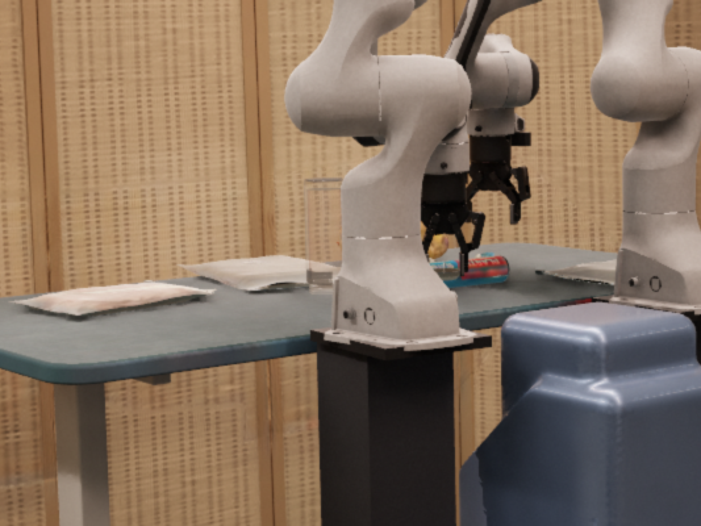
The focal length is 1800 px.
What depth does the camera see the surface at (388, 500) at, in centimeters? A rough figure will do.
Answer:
248 centimeters
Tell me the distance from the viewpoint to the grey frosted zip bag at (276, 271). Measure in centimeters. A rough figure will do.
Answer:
315 centimeters
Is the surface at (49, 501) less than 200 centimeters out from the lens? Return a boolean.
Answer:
False
